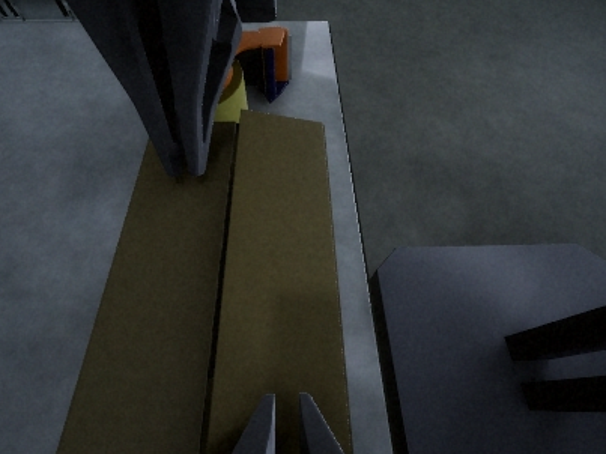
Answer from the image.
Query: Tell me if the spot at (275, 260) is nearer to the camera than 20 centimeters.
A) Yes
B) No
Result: A
